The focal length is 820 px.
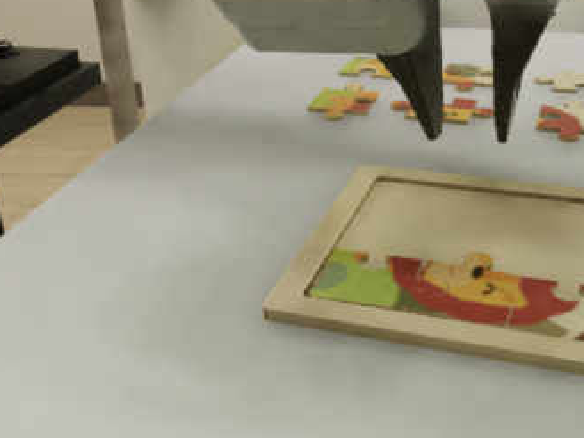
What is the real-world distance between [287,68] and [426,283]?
0.25m

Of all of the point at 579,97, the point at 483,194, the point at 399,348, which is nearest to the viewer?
the point at 399,348

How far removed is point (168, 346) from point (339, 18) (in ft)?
0.38

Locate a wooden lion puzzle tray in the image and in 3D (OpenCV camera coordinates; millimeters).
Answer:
[389,223], at (35, 2, 293)

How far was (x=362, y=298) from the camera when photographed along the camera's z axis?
0.25 meters

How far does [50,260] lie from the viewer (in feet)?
0.93

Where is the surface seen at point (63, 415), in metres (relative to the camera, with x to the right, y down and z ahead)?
(-0.059, 0.051, 0.212)

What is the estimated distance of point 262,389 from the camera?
218 mm

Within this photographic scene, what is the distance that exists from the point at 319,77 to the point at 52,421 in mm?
286

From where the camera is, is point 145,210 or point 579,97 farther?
point 579,97

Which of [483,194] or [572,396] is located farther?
[483,194]

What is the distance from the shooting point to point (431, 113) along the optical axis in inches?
11.77

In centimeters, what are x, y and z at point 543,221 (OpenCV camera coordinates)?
(8.9, 0.1, 28.9)

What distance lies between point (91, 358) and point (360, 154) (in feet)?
0.54

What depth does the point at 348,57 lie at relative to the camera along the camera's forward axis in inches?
19.07

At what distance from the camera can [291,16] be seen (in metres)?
0.16

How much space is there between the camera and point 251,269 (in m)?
0.27

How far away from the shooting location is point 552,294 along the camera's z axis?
243 mm
